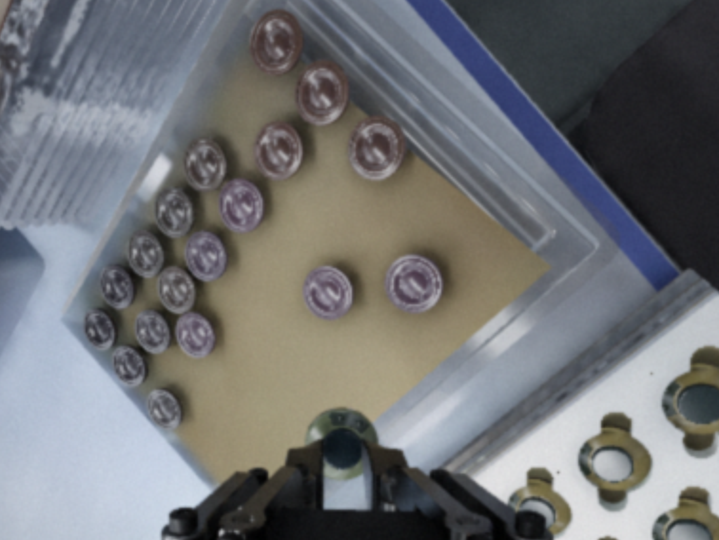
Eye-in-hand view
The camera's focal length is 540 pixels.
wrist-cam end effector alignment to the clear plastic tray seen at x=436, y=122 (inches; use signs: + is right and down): [2, -6]
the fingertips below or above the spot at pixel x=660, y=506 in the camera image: above
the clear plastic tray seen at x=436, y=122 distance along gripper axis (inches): 3
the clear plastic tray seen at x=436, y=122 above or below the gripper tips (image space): above
